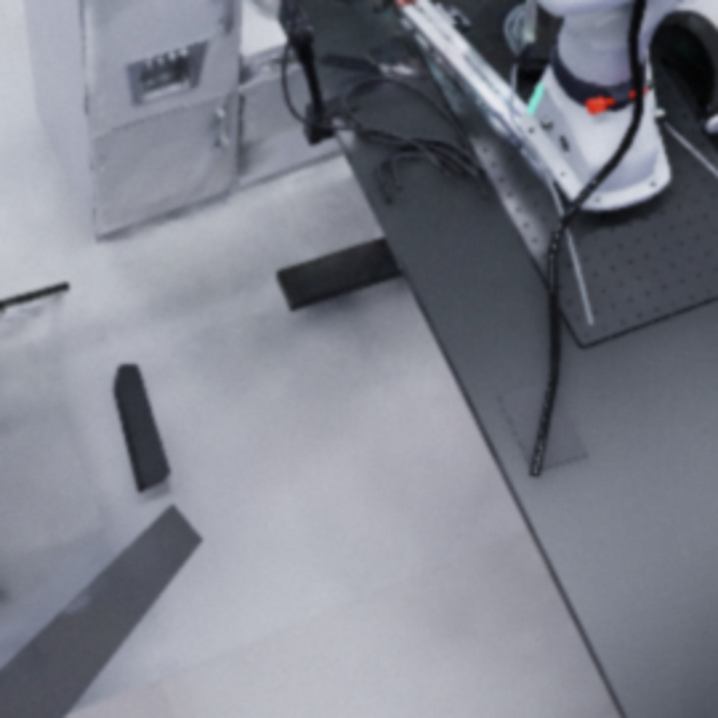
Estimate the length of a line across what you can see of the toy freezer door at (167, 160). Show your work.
Physical size ≈ 25.1 cm
Edges: (93, 186), (236, 138)
Apparent size = √((236 − 93)² + (186 − 138)²) = 151 px
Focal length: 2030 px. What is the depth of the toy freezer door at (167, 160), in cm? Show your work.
Distance from the camera = focal length × physical size / apparent size = 2030 × 25.1 / 151 = 337.4 cm
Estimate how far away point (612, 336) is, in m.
2.588
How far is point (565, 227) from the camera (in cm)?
258.3
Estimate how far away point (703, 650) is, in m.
2.402
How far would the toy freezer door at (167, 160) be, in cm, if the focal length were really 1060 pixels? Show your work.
Distance from the camera = focal length × physical size / apparent size = 1060 × 25.1 / 151 = 176.2 cm
